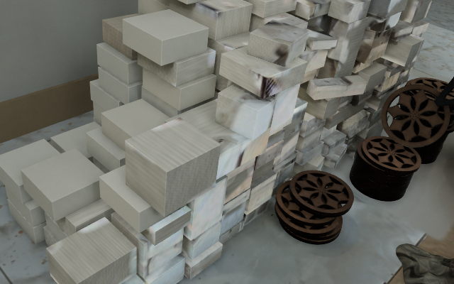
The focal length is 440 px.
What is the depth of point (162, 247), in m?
0.716
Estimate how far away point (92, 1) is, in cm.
106.3
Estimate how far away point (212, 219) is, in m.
0.769
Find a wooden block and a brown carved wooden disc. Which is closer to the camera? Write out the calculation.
Wooden block: at (164, 172), depth: about 57.8 cm
Brown carved wooden disc: at (403, 101), depth: about 96.1 cm
Compare the depths: 57.8 < 96.1
Closer: wooden block
